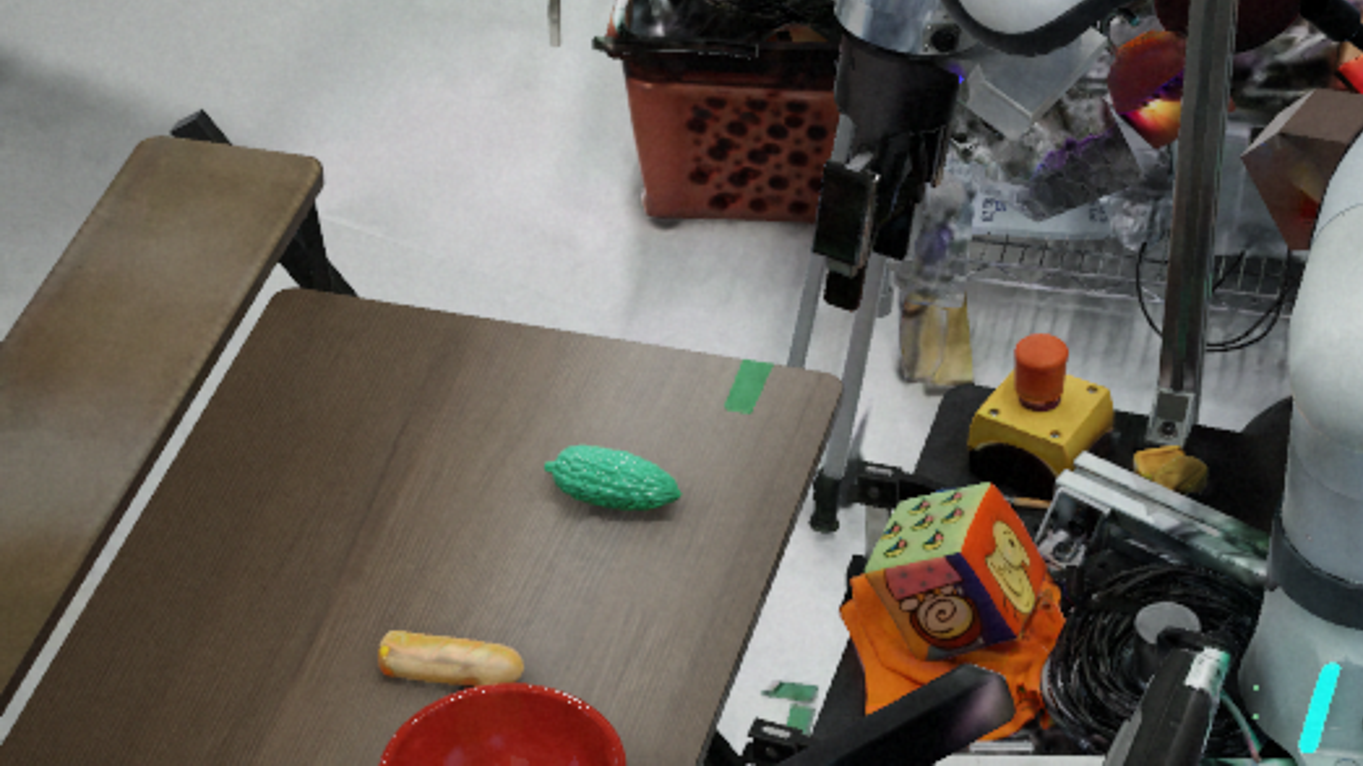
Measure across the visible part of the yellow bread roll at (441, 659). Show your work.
Real span ≈ 9.9 cm
Opposite edges: (378, 651), (523, 670)
Span in the image = √((523 - 378)² + (670 - 651)²) = 146 px
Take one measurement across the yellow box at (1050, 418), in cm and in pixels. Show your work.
Real span ≈ 9.0 cm
Opposite edges: (1009, 487), (1076, 378)
Span in the image = √((1076 - 1009)² + (487 - 378)²) = 128 px
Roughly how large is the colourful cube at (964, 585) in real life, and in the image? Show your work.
Real span ≈ 11.6 cm
Opposite edges: (913, 497), (998, 643)
Span in the image = √((998 - 913)² + (643 - 497)²) = 169 px
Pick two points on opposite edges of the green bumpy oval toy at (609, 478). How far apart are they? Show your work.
Real span ≈ 10.0 cm
Opposite edges: (545, 466), (679, 491)
Span in the image = √((679 - 545)² + (491 - 466)²) = 136 px
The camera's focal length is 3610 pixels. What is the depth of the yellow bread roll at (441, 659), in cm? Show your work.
Distance = focal length · real span / span in the image = 3610 · 9.9 / 146 = 244.8 cm
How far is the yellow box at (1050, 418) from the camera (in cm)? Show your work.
Distance = focal length · real span / span in the image = 3610 · 9.0 / 128 = 253.8 cm
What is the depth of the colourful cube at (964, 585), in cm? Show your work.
Distance = focal length · real span / span in the image = 3610 · 11.6 / 169 = 247.8 cm
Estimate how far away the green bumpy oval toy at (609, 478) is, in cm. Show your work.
Distance = focal length · real span / span in the image = 3610 · 10.0 / 136 = 265.4 cm
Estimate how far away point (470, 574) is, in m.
2.523
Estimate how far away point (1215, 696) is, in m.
2.236
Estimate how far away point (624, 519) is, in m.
2.567
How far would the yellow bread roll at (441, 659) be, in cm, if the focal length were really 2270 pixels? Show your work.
Distance = focal length · real span / span in the image = 2270 · 9.9 / 146 = 153.9 cm
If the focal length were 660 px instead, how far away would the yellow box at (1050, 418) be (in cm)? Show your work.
Distance = focal length · real span / span in the image = 660 · 9.0 / 128 = 46.4 cm
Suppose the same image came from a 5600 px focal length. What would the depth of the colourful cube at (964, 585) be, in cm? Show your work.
Distance = focal length · real span / span in the image = 5600 · 11.6 / 169 = 384.4 cm
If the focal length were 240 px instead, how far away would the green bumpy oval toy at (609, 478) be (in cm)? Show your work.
Distance = focal length · real span / span in the image = 240 · 10.0 / 136 = 17.6 cm
